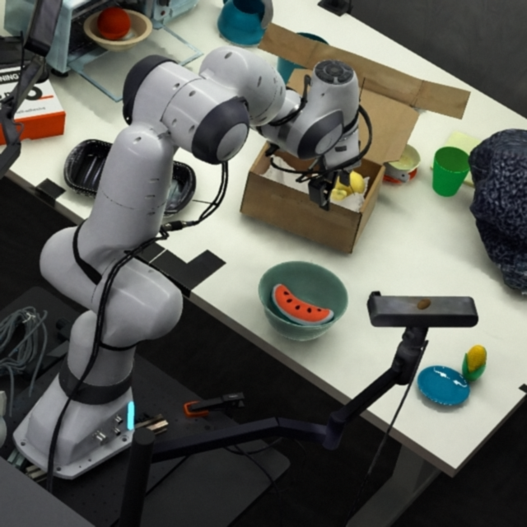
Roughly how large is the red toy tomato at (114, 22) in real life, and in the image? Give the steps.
True size ~ 6.8 cm
Endpoints: (114, 6), (114, 39)
Size in pixels = 39 - 6 = 33 px
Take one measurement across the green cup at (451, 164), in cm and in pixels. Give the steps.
True size ~ 10.1 cm
Endpoints: (450, 196), (452, 146)
Size in pixels = sqrt((452 - 450)**2 + (196 - 146)**2) = 50 px
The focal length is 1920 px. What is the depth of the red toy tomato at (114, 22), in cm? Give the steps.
Distance = focal length * true size / size in pixels = 1920 * 6.8 / 33 = 395.6 cm
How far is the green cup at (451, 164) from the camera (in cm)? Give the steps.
Distance = focal length * true size / size in pixels = 1920 * 10.1 / 50 = 387.8 cm
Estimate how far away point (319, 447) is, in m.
4.39
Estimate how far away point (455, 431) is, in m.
3.46
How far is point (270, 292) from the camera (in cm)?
356.5
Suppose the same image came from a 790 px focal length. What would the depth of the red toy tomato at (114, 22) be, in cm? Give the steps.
Distance = focal length * true size / size in pixels = 790 * 6.8 / 33 = 162.8 cm
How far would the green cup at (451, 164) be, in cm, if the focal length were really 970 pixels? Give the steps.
Distance = focal length * true size / size in pixels = 970 * 10.1 / 50 = 195.9 cm
